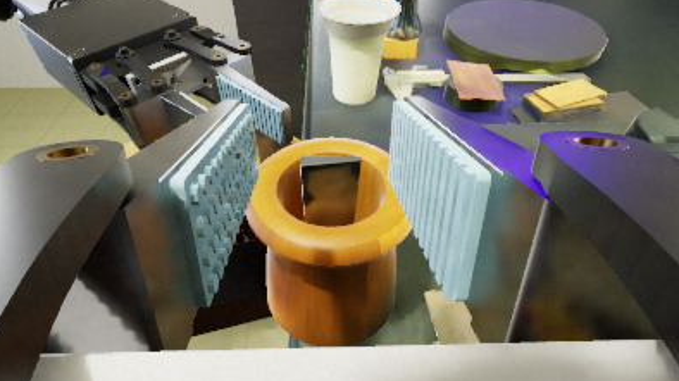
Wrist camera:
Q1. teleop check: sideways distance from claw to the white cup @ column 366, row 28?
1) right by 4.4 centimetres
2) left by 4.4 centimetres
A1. 1

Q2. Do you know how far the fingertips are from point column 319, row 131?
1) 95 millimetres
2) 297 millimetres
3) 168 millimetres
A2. 2

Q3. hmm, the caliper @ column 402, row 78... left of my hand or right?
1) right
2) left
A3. 1

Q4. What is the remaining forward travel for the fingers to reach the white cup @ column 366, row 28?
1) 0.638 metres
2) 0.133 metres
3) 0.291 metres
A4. 3

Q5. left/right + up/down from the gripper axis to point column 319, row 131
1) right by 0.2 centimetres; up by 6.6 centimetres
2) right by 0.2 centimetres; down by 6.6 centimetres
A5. 2

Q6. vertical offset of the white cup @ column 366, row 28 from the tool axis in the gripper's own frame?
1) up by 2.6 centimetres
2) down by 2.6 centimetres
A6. 1

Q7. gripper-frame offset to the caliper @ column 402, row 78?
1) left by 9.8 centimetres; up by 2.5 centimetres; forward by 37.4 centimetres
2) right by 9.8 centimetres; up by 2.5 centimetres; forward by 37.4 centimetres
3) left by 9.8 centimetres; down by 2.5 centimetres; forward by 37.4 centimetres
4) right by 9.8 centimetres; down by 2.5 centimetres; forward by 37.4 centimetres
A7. 4

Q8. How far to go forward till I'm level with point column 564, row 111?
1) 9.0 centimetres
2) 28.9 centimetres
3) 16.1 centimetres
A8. 2

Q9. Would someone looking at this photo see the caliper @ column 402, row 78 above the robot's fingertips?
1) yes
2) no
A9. 1

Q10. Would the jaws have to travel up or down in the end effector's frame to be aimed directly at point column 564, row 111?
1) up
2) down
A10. 2

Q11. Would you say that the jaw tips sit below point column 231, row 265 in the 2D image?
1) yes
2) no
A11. 2

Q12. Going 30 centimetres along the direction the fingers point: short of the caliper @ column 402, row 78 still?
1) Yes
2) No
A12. 1

